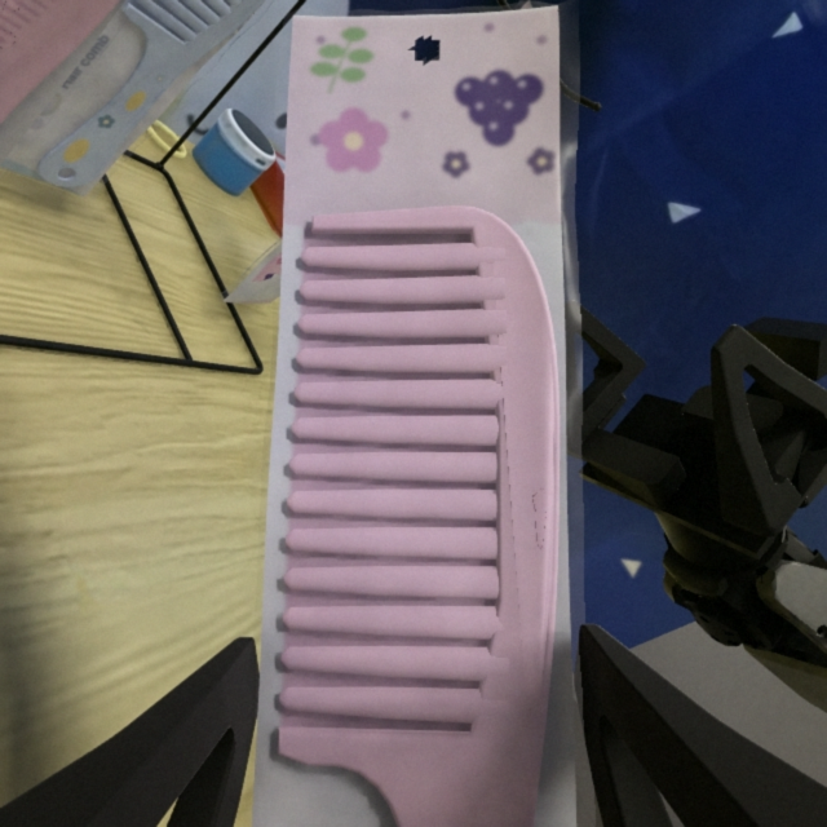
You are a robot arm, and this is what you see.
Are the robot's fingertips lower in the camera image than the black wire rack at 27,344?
yes
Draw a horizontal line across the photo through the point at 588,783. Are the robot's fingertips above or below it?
above
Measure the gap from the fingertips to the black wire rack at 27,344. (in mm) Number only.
268
